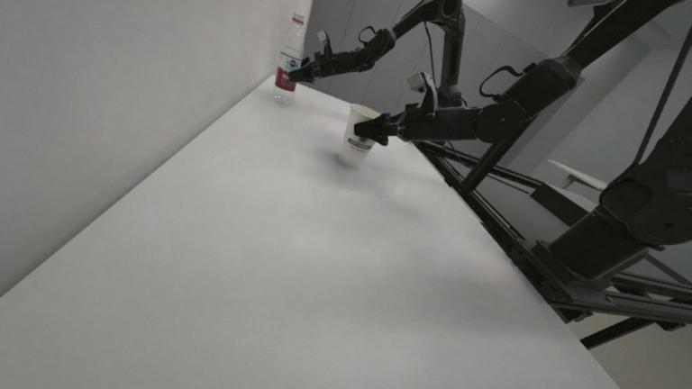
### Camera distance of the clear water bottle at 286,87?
64.3 cm.

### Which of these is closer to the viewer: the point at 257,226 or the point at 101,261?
The point at 101,261.

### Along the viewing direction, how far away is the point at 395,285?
26.5 cm.

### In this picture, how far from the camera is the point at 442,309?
26.3 cm.

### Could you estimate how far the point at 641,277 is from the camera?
52.8 cm.

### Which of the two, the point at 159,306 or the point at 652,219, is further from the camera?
The point at 652,219.

